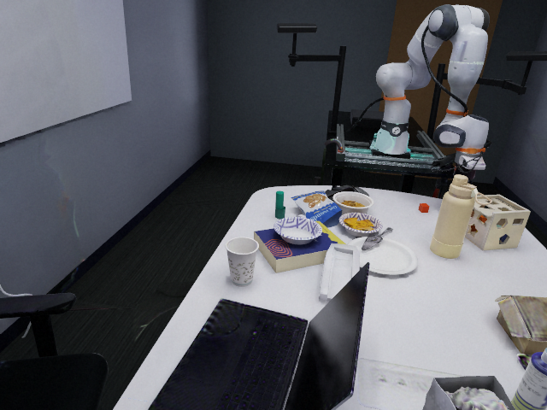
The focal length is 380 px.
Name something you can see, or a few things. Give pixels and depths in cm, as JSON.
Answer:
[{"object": "white bowl", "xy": [361, 197], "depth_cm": 152.7}, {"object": "patterned bowl", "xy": [355, 232], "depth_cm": 132.0}, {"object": "beige water bottle", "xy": [449, 232], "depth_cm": 120.0}, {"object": "paper cup", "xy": [245, 248], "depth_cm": 107.4}]

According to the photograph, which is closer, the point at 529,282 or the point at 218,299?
the point at 218,299

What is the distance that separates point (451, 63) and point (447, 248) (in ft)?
2.133

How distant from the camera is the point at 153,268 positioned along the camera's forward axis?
2385 mm

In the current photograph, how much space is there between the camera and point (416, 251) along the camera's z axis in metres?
1.267

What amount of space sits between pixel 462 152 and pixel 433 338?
795mm

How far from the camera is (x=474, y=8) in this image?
133.3 centimetres

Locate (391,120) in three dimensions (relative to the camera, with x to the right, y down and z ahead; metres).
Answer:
(0.525, -0.377, 1.705)

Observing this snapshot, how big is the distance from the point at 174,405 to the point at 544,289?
1051 millimetres

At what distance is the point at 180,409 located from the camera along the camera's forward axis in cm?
69.3

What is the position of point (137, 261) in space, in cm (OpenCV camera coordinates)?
(-86.6, 36.1, 244.3)

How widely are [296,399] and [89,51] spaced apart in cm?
209.3

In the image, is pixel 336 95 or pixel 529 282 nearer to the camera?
pixel 529 282

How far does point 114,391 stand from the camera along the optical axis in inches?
62.62

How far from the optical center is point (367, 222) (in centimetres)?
138.4

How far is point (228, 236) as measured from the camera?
1.294 metres

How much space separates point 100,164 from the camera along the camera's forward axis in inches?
91.83

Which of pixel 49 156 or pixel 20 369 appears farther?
pixel 49 156
